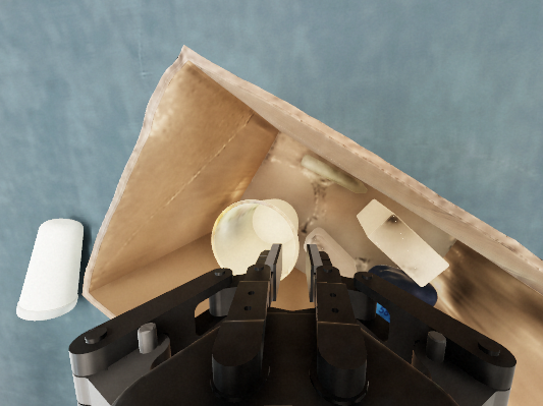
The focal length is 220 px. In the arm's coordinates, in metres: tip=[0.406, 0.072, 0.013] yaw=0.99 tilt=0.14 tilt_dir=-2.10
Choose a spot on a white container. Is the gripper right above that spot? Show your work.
White container: at (60, 273)
Where the gripper would land: (298, 249)
Error right in the picture: about -0.304 m
Error up in the picture: about -0.074 m
Picture right, in the arm's axes = (cos(yaw), sin(yaw)) = (cos(0.99), sin(0.99)) = (0.549, 0.836)
Picture up, in the arm's axes = (-sin(yaw), cos(yaw)) = (-0.836, 0.549)
Move = error right * picture right + error up * picture up = -0.304 * (0.549, 0.836) + (-0.074) * (-0.836, 0.549) = (-0.105, -0.295) m
New position = tip + move = (0.406, 0.072) + (-0.105, -0.295) = (0.301, -0.223) m
Distance to move = sqrt((-0.105)^2 + (-0.295)^2) = 0.313 m
Lined up (within 0.02 m)? 0.313 >= 0.02, so no
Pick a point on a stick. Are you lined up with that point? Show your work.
Stick: at (338, 174)
Where the gripper would land: (298, 249)
Error right in the picture: about 0.031 m
Error up in the picture: about 0.056 m
Picture right, in the arm's axes = (cos(yaw), sin(yaw)) = (cos(0.99), sin(0.99)) = (0.549, 0.836)
Picture up, in the arm's axes = (-sin(yaw), cos(yaw)) = (-0.836, 0.549)
Move = error right * picture right + error up * picture up = 0.031 * (0.549, 0.836) + 0.056 * (-0.836, 0.549) = (-0.030, 0.057) m
New position = tip + move = (0.406, 0.072) + (-0.030, 0.057) = (0.376, 0.129) m
Distance to move = sqrt((-0.030)^2 + 0.057^2) = 0.064 m
Lined up (within 0.02 m)? 0.064 >= 0.02, so no
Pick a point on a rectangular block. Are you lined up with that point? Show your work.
Rectangular block: at (396, 232)
Where the gripper would land: (298, 249)
Error right in the picture: about 0.072 m
Error up in the picture: about 0.018 m
Picture right, in the arm's axes = (cos(yaw), sin(yaw)) = (cos(0.99), sin(0.99)) = (0.549, 0.836)
Picture up, in the arm's axes = (-sin(yaw), cos(yaw)) = (-0.836, 0.549)
Move = error right * picture right + error up * picture up = 0.072 * (0.549, 0.836) + 0.018 * (-0.836, 0.549) = (0.024, 0.070) m
New position = tip + move = (0.406, 0.072) + (0.024, 0.070) = (0.430, 0.142) m
Distance to move = sqrt(0.024^2 + 0.070^2) = 0.074 m
Lined up (within 0.02 m)? 0.074 >= 0.02, so no
